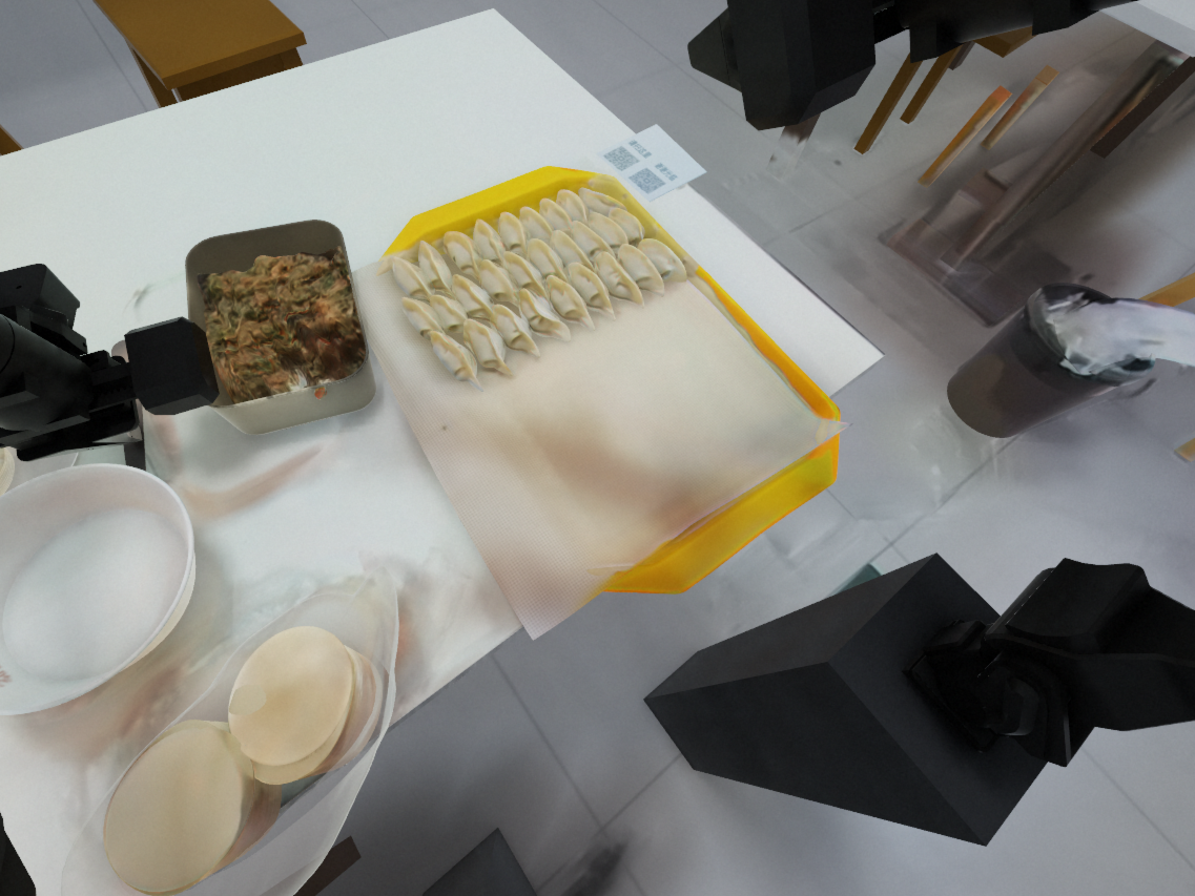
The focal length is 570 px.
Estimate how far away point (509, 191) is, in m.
0.59
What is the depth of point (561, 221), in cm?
58.6
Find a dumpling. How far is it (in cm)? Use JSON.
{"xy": [586, 277], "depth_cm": 53.9}
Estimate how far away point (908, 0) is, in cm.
21.3
